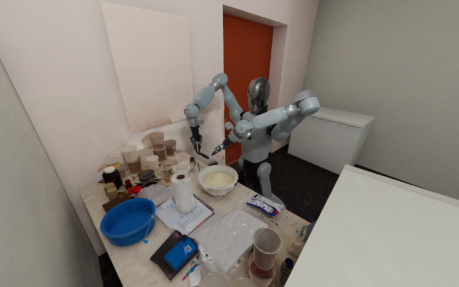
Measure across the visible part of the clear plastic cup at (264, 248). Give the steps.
Real size ≈ 10.0 cm
Edge pixels: (253, 248), (280, 248)
Size in the image = 280 - 253 = 27 px
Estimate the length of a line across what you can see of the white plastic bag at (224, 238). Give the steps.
Real size ≈ 30.1 cm
Edge pixels: (209, 254), (250, 213)
Size in the image = √((250 - 209)² + (254 - 213)²) = 58 px
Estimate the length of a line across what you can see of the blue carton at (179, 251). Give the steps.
Real size ≈ 8.2 cm
Edge pixels: (174, 246), (187, 259)
Size in the image = √((187 - 174)² + (259 - 246)²) = 18 px
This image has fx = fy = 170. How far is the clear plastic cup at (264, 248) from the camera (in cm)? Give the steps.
Depth = focal length × real size / size in the image = 170 × 10.0 / 27 = 63.0 cm
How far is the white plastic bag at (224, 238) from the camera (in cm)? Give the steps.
Depth = focal length × real size / size in the image = 170 × 30.1 / 58 = 88.2 cm
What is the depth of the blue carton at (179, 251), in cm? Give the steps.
Depth = focal length × real size / size in the image = 170 × 8.2 / 18 = 77.4 cm
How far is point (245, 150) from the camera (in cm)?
136.8
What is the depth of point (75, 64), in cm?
104.6
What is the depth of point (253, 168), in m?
1.41
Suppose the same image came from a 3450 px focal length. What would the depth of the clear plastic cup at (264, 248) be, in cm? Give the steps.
Depth = focal length × real size / size in the image = 3450 × 10.0 / 27 = 1277.8 cm
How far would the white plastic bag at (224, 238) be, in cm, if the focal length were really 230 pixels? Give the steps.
Depth = focal length × real size / size in the image = 230 × 30.1 / 58 = 119.4 cm
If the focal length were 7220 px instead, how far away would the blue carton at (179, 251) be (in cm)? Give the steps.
Depth = focal length × real size / size in the image = 7220 × 8.2 / 18 = 3289.1 cm
